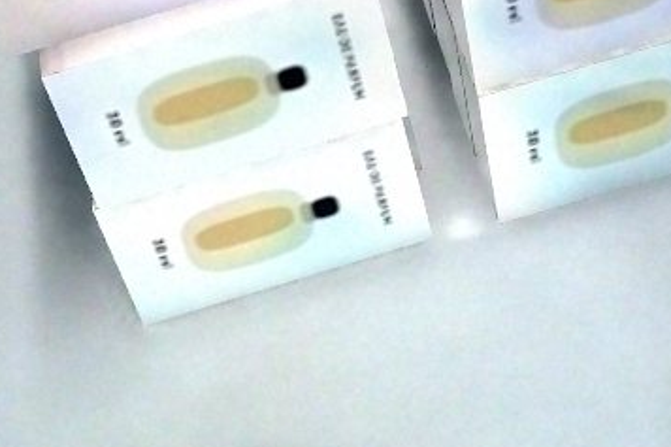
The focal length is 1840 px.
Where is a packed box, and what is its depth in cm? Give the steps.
Location: (279, 49)
Opposite edges: (60, 119), (382, 12)
Span in the image = √((382 − 60)² + (119 − 12)²) = 339 px
Actual span ≈ 8.9 cm
Depth = focal length × actual span ÷ span in the image = 1840 × 8.9 ÷ 339 = 48.3 cm
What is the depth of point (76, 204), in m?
0.589
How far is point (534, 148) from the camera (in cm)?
52.0
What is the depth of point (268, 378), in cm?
51.9
